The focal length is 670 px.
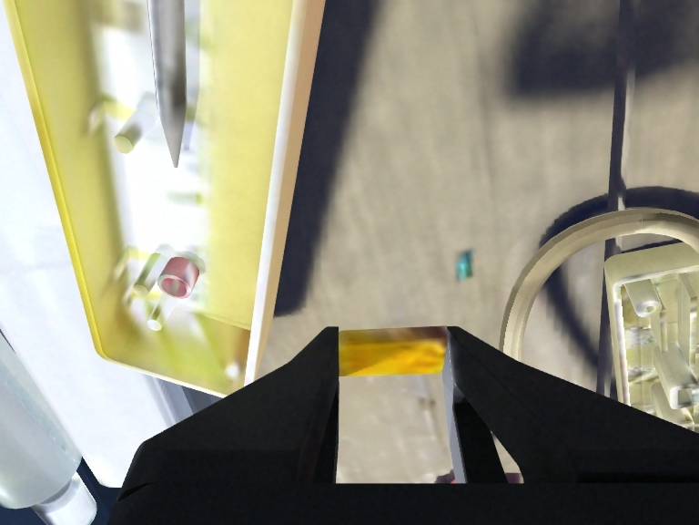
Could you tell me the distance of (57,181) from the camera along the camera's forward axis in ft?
0.545

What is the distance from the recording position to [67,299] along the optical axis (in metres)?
0.277

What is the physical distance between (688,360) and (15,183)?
0.810ft

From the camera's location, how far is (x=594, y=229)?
19.8 cm

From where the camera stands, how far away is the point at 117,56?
0.166m

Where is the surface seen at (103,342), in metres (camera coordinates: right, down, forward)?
(-0.081, 0.026, 0.220)

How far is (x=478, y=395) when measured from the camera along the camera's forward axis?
0.116 metres

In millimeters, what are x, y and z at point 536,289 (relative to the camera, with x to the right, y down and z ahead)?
(57, 8, 206)

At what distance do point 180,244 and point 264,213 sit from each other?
0.115 feet

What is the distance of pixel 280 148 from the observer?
144mm

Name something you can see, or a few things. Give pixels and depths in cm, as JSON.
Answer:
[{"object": "small pinkish cap", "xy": [182, 279], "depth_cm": 21.2}, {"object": "small yellow-orange block", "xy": [391, 351], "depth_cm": 14.9}, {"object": "screwdriver", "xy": [165, 76], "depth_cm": 15.5}]

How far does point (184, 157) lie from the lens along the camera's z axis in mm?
186

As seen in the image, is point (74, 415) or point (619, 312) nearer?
point (619, 312)

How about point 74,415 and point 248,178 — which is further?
point 74,415

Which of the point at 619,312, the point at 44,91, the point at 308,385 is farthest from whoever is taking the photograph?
the point at 619,312

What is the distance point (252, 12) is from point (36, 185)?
127 mm

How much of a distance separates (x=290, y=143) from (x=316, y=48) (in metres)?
0.023

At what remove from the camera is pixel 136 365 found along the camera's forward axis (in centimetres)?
22.5
